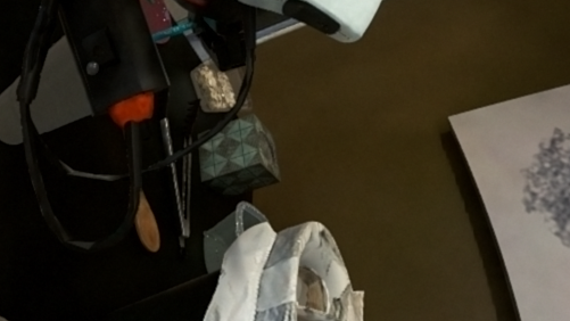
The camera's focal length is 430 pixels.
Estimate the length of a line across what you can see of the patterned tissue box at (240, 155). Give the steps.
True span ≈ 16.7 cm
Endpoints: (200, 167), (275, 145)
Span in the image = sqrt((275 - 200)^2 + (167 - 145)^2) = 78 px
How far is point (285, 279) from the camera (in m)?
0.337
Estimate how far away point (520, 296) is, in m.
0.577
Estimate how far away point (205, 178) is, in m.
0.839
